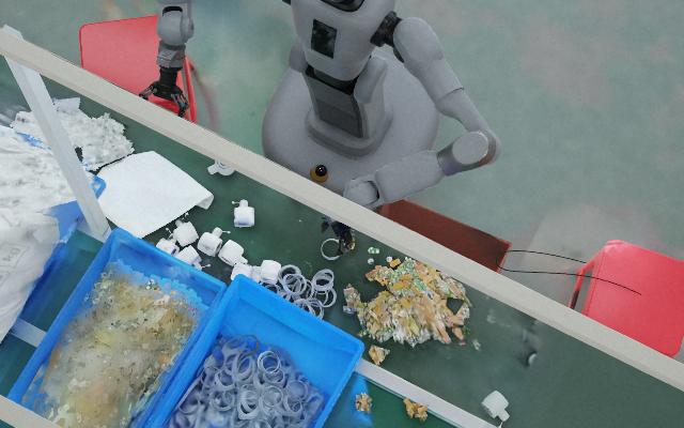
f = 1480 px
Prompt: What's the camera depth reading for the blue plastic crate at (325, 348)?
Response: about 4.23 metres

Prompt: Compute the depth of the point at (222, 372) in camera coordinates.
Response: about 4.18 metres

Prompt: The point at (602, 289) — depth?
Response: about 4.59 metres

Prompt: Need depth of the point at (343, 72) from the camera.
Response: about 4.16 metres

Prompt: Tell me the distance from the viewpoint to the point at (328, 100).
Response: about 4.56 metres

